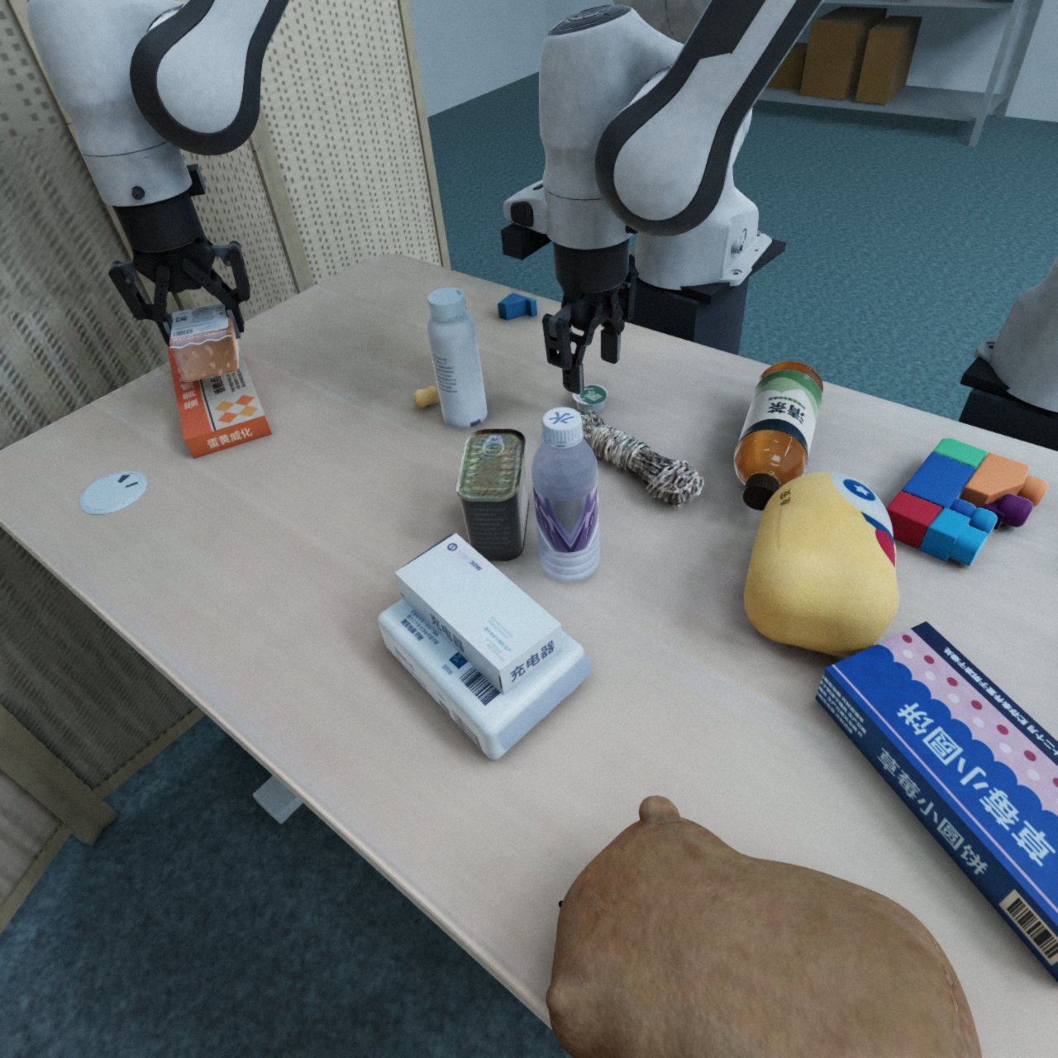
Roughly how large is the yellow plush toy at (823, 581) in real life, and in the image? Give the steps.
Actual size ≈ 14.8 cm
Endpoints: (808, 648), (849, 476)
Size in pixels = √((849 − 808)² + (648 − 476)²) = 177 px
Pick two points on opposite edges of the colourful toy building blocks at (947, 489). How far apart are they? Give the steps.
Actual size ≈ 8.4 cm
Endpoints: (919, 467), (995, 529)
Size in pixels = √((995 − 919)² + (529 − 467)²) = 98 px
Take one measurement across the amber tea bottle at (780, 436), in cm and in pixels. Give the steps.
Actual size ≈ 6.7 cm
Endpoints: (743, 424), (810, 446)
Size in pixels = √((810 − 743)² + (446 − 424)²) = 71 px
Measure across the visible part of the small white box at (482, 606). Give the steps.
Actual size ≈ 6.7 cm
Endpoints: (448, 642), (509, 579)
Size in pixels = √((509 − 448)² + (642 − 579)²) = 88 px
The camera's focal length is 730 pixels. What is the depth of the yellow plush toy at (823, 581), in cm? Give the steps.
Depth = focal length × actual size / size in pixels = 730 × 14.8 / 177 = 61.0 cm
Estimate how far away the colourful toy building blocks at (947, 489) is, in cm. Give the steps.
Depth = focal length × actual size / size in pixels = 730 × 8.4 / 98 = 62.6 cm
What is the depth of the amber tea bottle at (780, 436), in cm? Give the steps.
Depth = focal length × actual size / size in pixels = 730 × 6.7 / 71 = 68.9 cm
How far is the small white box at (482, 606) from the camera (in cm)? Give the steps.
Depth = focal length × actual size / size in pixels = 730 × 6.7 / 88 = 55.6 cm
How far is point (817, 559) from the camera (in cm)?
54.0
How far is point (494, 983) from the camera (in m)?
1.094
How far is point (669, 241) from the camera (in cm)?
100.2
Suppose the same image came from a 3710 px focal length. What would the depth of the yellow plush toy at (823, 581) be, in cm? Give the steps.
Depth = focal length × actual size / size in pixels = 3710 × 14.8 / 177 = 310.2 cm
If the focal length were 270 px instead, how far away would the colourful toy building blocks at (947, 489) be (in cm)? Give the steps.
Depth = focal length × actual size / size in pixels = 270 × 8.4 / 98 = 23.1 cm
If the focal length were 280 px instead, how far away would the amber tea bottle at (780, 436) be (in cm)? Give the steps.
Depth = focal length × actual size / size in pixels = 280 × 6.7 / 71 = 26.4 cm
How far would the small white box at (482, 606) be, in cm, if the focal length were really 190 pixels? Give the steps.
Depth = focal length × actual size / size in pixels = 190 × 6.7 / 88 = 14.5 cm
